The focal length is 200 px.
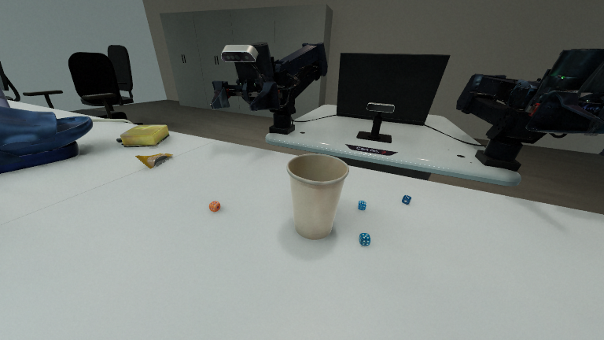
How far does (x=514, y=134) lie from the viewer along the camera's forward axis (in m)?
0.45

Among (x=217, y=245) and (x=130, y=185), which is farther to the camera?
(x=130, y=185)

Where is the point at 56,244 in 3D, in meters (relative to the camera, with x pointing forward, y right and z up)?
(0.238, -0.291, -0.088)

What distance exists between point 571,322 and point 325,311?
0.23 meters

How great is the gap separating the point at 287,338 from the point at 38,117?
619 mm

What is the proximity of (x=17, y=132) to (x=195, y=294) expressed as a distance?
504mm

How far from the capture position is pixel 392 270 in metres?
0.23

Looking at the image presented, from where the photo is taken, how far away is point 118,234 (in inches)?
10.03

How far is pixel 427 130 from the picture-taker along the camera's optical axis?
0.80 meters

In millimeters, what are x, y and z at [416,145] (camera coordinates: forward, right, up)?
(618, 352, 74)

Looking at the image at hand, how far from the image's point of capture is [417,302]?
0.640 ft

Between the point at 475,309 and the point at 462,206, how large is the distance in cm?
19.8

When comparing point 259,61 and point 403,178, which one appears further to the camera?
point 259,61

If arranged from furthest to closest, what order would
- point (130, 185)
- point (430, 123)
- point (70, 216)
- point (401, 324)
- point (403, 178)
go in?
point (430, 123), point (403, 178), point (130, 185), point (70, 216), point (401, 324)

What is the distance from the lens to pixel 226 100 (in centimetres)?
48.4

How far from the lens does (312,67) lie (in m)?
0.74

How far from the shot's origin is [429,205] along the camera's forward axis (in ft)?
1.12
